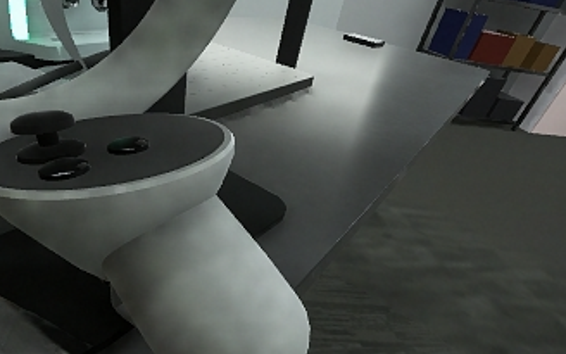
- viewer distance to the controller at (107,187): 6 cm
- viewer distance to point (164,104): 16 cm
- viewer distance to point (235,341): 6 cm
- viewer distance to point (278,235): 20 cm
